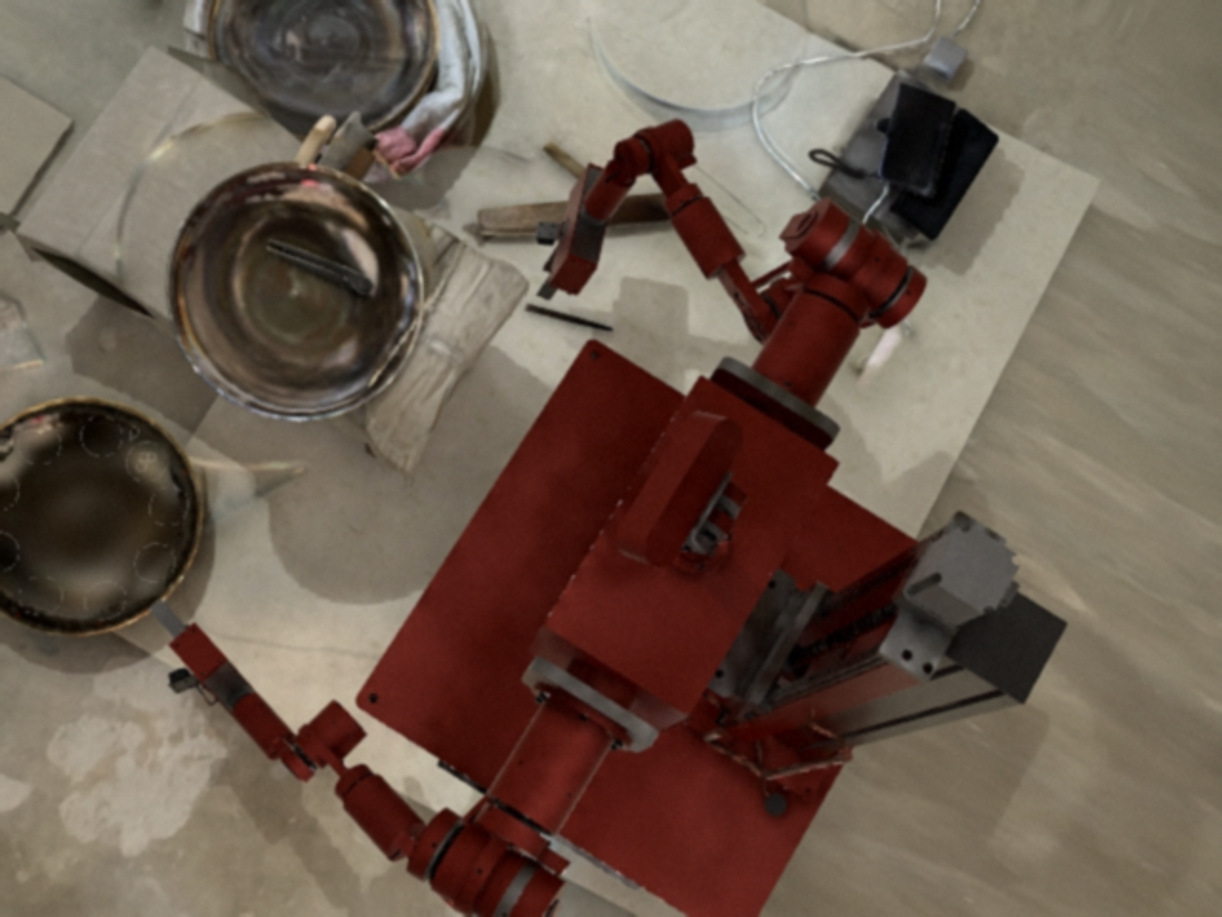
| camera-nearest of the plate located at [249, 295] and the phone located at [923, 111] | plate |
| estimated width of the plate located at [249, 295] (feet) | 1 |
